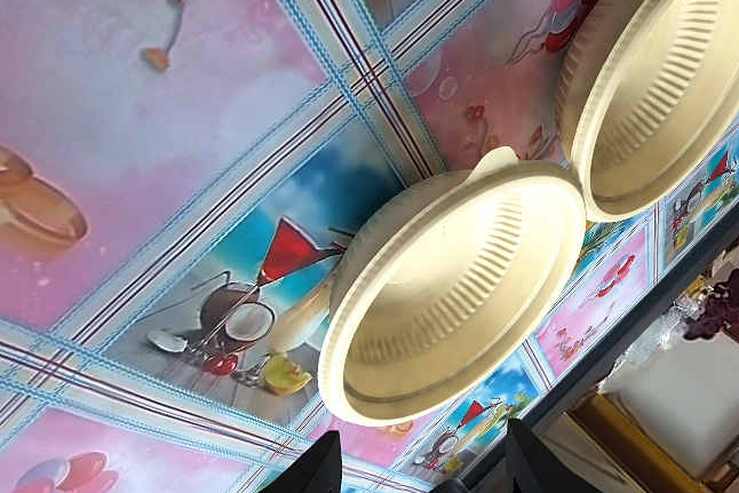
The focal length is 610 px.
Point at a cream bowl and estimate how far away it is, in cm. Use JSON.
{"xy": [420, 305], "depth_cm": 33.6}
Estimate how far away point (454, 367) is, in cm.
33.2
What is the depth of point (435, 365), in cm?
33.0
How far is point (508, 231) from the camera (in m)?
0.33
